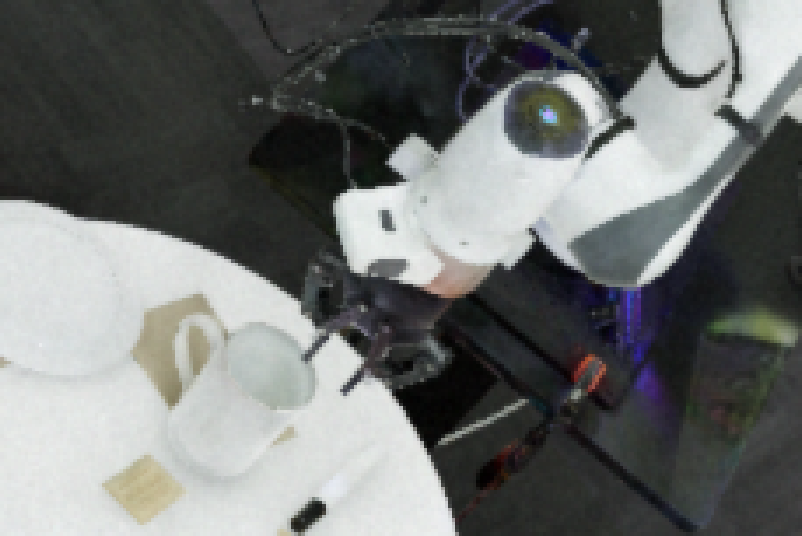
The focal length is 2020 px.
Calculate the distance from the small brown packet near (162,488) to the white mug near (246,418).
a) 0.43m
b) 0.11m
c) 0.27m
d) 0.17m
b) 0.11m

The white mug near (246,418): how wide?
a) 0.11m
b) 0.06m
a) 0.11m

